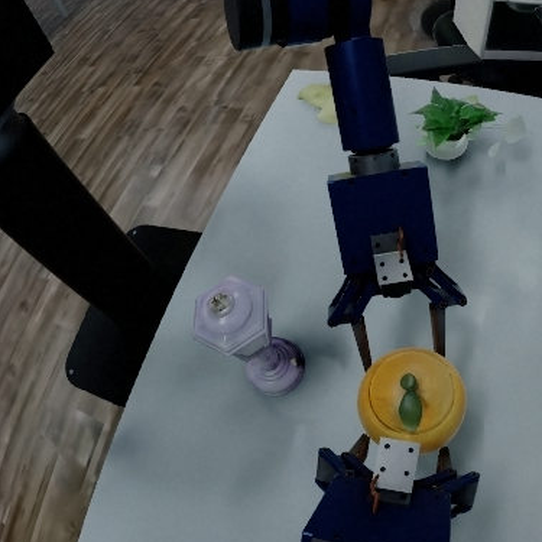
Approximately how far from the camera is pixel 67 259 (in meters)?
0.755

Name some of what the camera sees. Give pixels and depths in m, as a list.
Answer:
- purple lantern lamp [233,324]: 0.396 m
- orange jar [441,434]: 0.344 m

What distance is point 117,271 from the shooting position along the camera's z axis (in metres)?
0.851

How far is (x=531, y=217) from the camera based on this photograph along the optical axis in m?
0.557

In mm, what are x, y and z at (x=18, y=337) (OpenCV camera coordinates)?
(-1071, 270, 1720)

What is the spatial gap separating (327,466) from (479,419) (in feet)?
0.727

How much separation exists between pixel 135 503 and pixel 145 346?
22.40 inches

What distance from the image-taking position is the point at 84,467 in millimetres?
1365

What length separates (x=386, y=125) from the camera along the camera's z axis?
1.094ft

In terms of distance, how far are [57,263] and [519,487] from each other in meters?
0.775

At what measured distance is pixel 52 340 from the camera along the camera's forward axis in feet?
5.435

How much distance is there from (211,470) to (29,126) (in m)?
0.550

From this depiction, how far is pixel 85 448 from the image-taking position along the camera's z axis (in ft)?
4.583

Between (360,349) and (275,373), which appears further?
(275,373)

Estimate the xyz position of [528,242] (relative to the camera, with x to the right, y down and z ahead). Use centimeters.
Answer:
(34.1, -4.0, 54.1)

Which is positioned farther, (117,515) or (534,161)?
(534,161)

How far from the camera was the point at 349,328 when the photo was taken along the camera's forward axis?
0.555m
